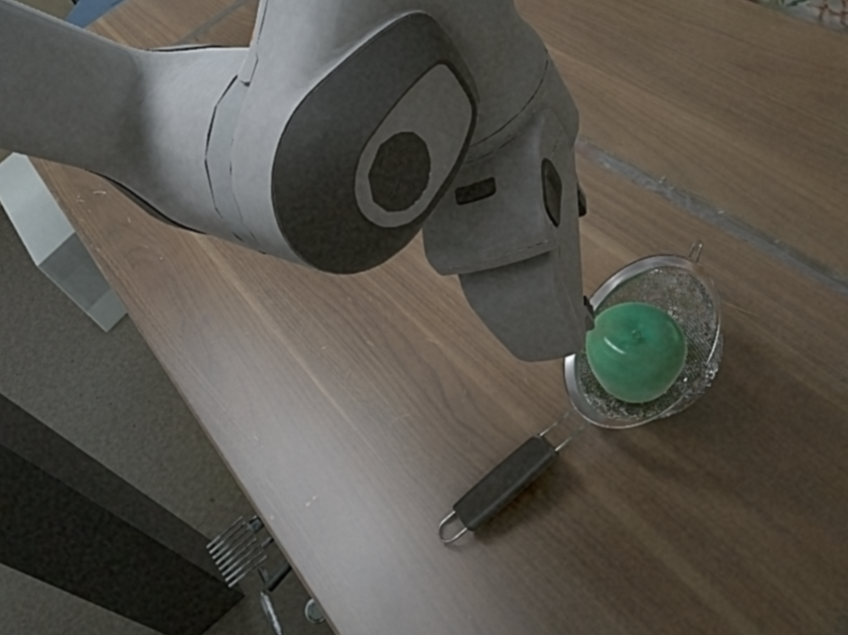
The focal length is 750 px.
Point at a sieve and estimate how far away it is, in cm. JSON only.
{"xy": [486, 491], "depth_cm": 57.4}
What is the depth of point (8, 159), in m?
2.119
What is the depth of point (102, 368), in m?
1.971
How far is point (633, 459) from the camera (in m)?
0.570
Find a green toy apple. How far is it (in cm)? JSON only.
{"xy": [629, 344], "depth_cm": 54.3}
